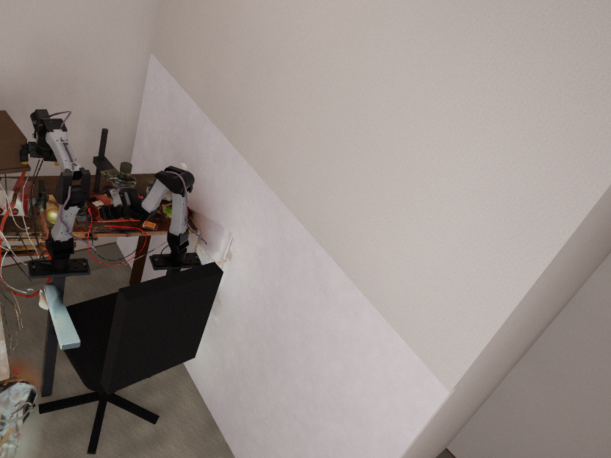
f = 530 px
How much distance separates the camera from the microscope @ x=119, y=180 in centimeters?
about 229 cm
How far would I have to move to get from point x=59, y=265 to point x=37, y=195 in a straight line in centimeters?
about 38 cm
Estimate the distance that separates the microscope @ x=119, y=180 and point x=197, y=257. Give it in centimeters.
about 47 cm
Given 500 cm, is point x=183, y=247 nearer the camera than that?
yes
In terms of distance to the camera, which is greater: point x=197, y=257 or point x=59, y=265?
point x=197, y=257
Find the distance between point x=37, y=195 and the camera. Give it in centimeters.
about 219 cm
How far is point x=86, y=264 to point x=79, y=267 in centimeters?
about 3 cm
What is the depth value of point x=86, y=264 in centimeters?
about 209 cm
